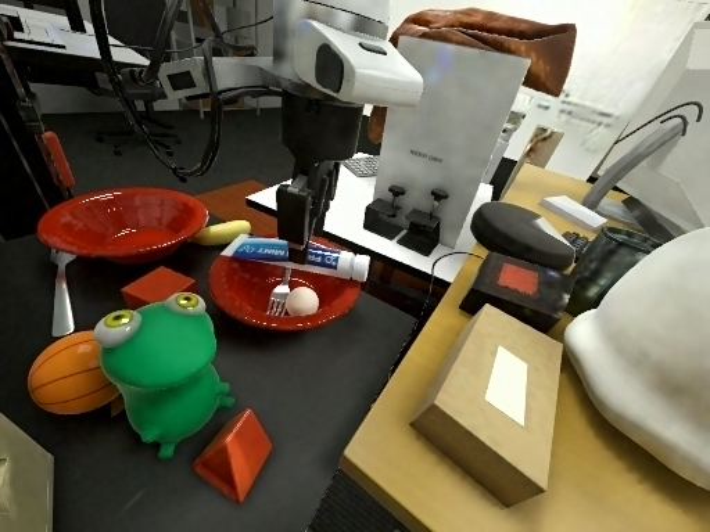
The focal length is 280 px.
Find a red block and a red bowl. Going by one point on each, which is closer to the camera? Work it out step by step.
Red block: at (241, 446), depth: about 20.7 cm
Red bowl: at (131, 218), depth: about 42.4 cm
Depths: 20.7 < 42.4
Closer: red block
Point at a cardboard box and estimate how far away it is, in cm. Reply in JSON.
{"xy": [506, 378], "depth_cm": 25.2}
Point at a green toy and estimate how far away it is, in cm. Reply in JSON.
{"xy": [164, 340], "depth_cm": 18.1}
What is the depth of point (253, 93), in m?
0.207
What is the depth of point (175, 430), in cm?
20.8
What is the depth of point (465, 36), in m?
0.745
